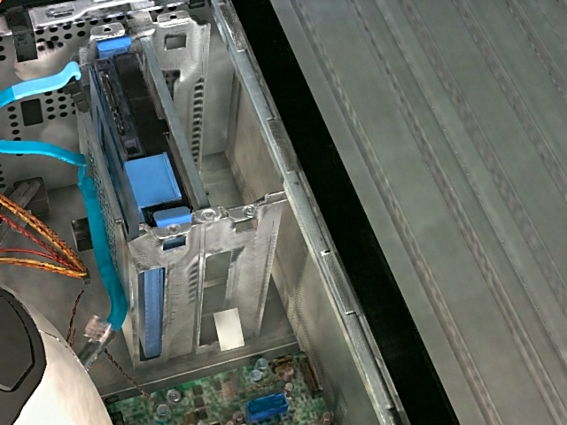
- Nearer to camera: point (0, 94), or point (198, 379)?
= point (0, 94)
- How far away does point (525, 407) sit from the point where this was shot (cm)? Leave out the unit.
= 61.5
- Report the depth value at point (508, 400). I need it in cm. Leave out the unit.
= 61.7
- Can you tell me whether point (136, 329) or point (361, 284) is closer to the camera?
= point (361, 284)
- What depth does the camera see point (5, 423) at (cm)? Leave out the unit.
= 25.4
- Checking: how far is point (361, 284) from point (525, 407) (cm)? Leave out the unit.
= 21.5
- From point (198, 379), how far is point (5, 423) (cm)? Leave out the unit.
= 33.5
